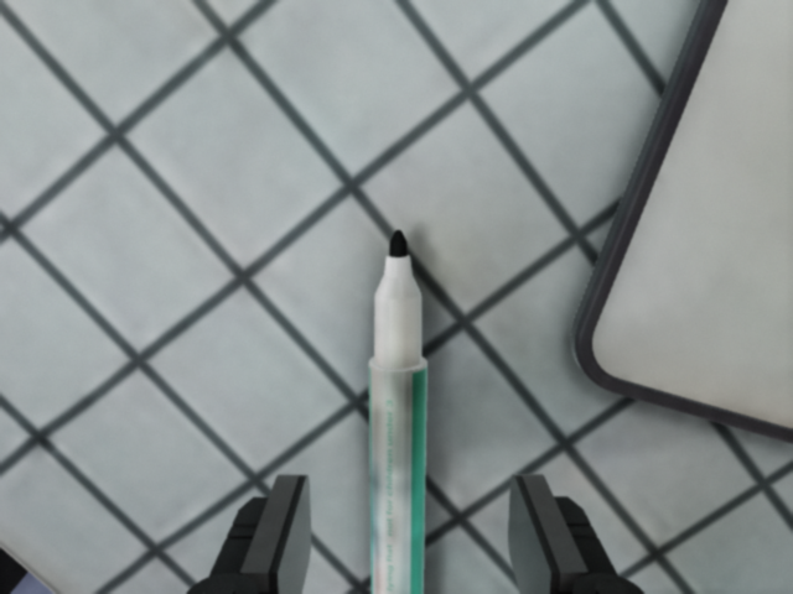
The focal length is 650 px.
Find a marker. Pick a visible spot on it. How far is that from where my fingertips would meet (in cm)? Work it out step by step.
Where the fingertips would meet: at (410, 520), depth ≈ 14.8 cm
Marker: at (399, 376), depth ≈ 16.3 cm
Ahead = object depth − fingertip depth = 16.3 − 14.8 = 1.5 cm
Right of the fingertips ≈ -0.2 cm
Down from the fingertips ≈ -3.1 cm
Straight-line distance = √(ahead² + right² + down²) = √(1.5² + (-0.2)² + (-3.1)²) = 3.4 cm
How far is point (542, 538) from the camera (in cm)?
12.3
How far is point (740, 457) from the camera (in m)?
0.187
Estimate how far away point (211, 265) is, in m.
0.171
